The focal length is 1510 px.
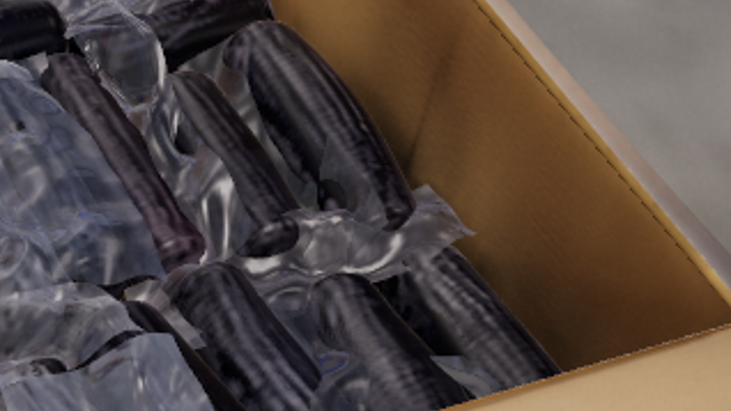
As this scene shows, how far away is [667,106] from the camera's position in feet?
3.185

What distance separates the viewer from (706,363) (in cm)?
51.7

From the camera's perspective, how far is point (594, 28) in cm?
101.4

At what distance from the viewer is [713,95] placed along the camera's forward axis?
3.246 ft

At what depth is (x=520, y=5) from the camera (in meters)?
1.016

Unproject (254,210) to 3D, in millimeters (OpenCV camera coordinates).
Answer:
(-51, 2, 684)

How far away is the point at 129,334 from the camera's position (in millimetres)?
609

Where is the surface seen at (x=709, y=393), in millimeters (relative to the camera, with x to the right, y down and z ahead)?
(109, 60, 495)

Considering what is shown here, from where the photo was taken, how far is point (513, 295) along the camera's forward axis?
2.218ft

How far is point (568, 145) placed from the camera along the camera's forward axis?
0.621 m

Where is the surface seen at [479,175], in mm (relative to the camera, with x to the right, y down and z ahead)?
(50, -13, 682)

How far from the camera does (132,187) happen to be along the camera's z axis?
0.688 metres
